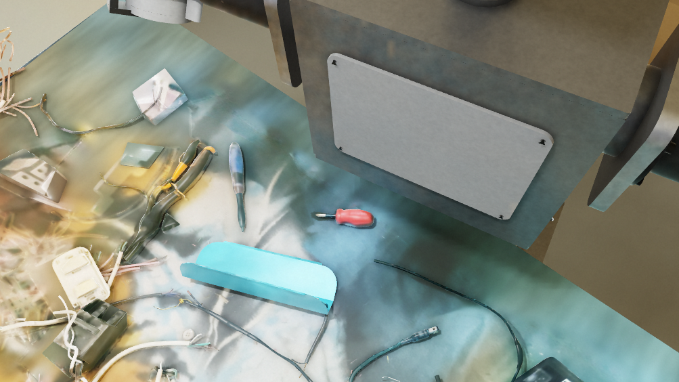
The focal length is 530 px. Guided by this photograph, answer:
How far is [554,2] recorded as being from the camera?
17.62 inches

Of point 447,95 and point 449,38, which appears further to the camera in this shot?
point 447,95

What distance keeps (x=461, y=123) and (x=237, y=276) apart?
40.2cm

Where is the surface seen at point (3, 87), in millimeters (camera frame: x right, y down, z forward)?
(-638, -196, 994)

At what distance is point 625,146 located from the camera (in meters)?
0.483

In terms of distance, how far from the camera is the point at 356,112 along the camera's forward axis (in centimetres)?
56.4

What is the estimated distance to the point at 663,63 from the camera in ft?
1.581

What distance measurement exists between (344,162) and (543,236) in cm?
71.9

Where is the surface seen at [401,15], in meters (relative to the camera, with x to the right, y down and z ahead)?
(0.052, -0.149, 0.448)

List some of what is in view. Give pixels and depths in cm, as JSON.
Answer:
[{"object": "black electrical block", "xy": [102, 330], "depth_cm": 73.7}, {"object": "cream wall switch", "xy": [82, 267], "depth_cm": 81.5}, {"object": "dark cord", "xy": [521, 358], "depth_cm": 72.4}, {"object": "blue lamp casing", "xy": [259, 273], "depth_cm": 82.2}, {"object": "red screwdriver", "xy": [345, 218], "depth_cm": 84.0}]

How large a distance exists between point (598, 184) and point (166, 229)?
643 millimetres

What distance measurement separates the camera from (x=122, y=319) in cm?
77.2

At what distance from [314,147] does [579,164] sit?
13.18 inches

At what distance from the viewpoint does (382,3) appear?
0.455m

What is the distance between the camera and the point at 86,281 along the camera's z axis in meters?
0.799

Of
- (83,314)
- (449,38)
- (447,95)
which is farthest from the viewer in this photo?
(83,314)

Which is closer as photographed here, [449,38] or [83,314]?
[449,38]

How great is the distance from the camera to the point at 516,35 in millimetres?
432
